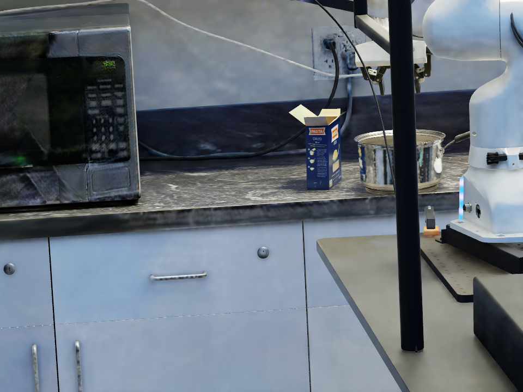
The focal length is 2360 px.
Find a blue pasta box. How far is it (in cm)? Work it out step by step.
Location: (329, 133)
Endpoints: (311, 189), (317, 115)
Span in pixels = √((317 − 311)² + (189 − 115)²) = 74 px
Actual span ≈ 15.0 cm
Depth = focal length × actual span ÷ span in pixels = 2360 × 15.0 ÷ 74 = 478.4 cm
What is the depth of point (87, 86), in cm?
448.2
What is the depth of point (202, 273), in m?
4.502
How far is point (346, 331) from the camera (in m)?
4.538
